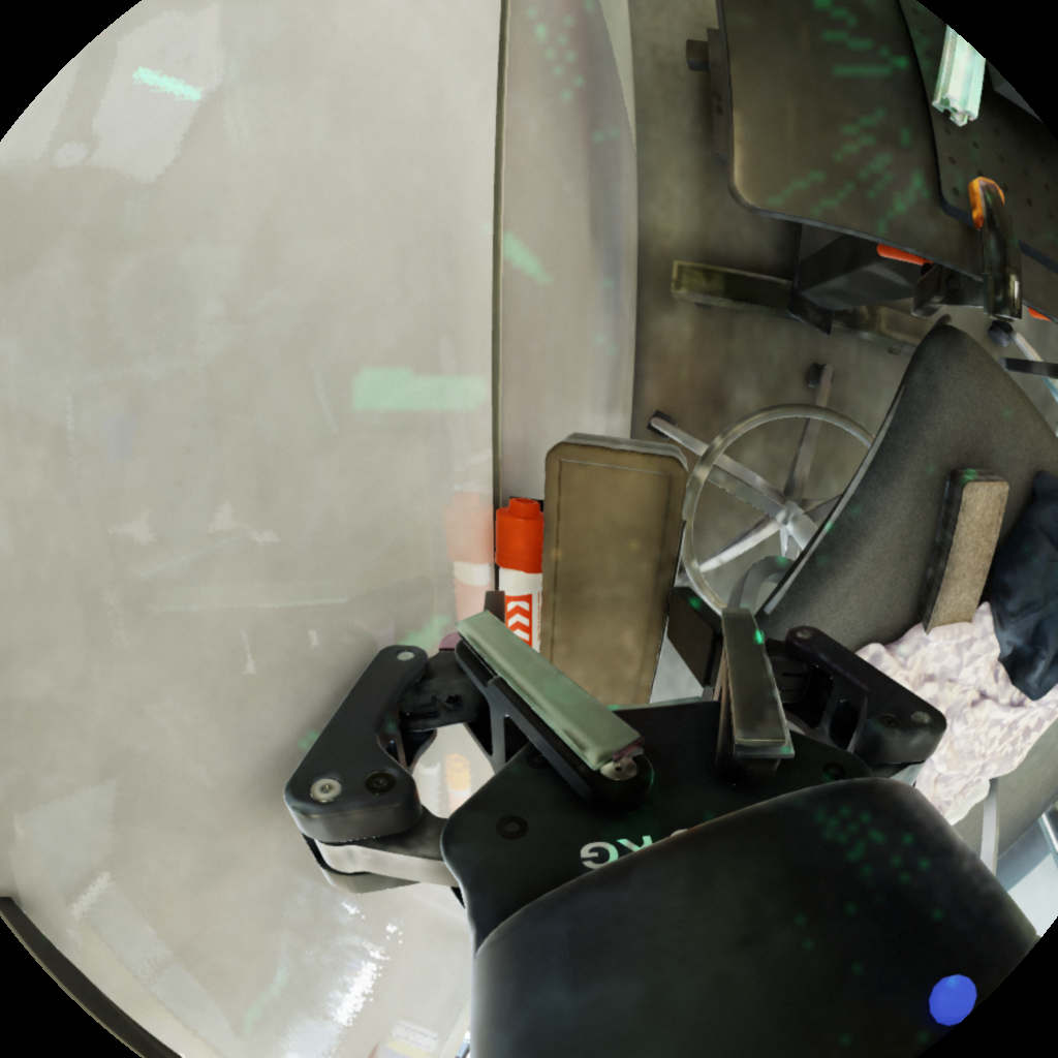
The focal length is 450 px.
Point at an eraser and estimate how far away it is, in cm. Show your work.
Pixel: (640, 516)
Edge pixels: (542, 561), (672, 579)
Size in the image = sqrt((672 - 542)**2 + (579 - 561)**2) = 131 px
True size ~ 5.0 cm
Depth = focal length * true size / size in the image = 450 * 5.0 / 131 = 17.2 cm
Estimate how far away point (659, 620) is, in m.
0.168
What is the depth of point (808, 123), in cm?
16.3
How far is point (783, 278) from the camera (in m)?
0.796
